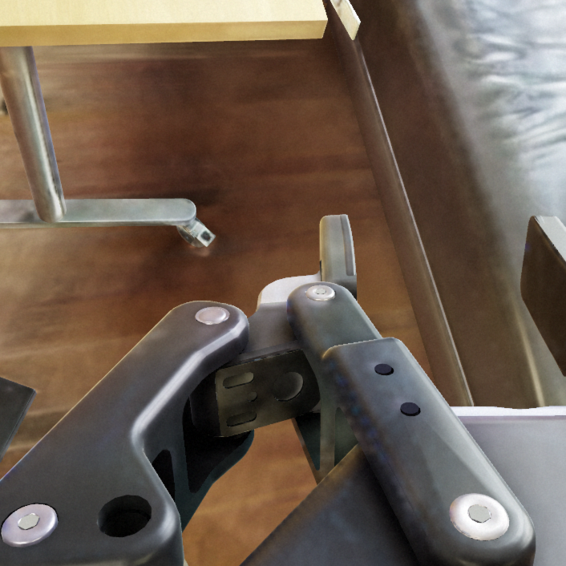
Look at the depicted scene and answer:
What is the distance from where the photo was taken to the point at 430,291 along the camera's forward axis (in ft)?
4.31

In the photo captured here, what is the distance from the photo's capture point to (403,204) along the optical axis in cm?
138.3

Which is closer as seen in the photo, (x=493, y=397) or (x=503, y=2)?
(x=493, y=397)

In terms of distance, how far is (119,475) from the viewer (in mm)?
86

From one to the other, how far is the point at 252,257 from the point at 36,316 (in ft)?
1.44

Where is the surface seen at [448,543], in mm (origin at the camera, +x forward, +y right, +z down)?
(71, 17, 26)

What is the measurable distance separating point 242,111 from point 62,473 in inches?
63.97

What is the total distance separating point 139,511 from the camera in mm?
84

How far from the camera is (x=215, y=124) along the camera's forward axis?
1.62 m

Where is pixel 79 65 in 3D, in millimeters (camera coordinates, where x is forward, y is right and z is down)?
(1624, -472, -506)

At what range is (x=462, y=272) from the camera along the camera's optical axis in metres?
1.18

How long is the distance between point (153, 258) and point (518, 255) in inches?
29.36

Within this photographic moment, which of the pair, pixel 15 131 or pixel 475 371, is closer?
pixel 15 131

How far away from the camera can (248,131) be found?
163.0 centimetres

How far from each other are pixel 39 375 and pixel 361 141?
88.6 centimetres

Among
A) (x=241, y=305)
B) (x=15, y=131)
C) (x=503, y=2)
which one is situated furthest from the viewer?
(x=241, y=305)

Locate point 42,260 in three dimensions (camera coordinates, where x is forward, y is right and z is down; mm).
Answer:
(1422, -476, -47)

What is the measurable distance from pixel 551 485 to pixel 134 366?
0.195ft

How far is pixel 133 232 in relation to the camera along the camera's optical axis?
1.48m

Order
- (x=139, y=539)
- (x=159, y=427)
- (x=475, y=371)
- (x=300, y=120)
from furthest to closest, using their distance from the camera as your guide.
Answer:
1. (x=300, y=120)
2. (x=475, y=371)
3. (x=159, y=427)
4. (x=139, y=539)

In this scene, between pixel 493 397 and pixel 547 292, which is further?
pixel 493 397

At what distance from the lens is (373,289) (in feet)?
4.99

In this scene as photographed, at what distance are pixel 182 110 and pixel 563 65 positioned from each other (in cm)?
84.8
